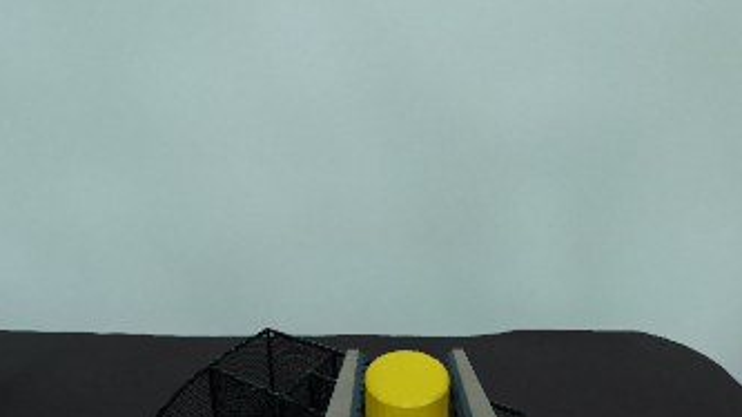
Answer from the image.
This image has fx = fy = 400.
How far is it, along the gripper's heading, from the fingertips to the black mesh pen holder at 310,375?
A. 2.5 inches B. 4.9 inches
B
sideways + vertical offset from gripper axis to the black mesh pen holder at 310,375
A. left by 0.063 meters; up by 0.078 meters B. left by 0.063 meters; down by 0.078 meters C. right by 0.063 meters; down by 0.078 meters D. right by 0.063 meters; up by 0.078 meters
B
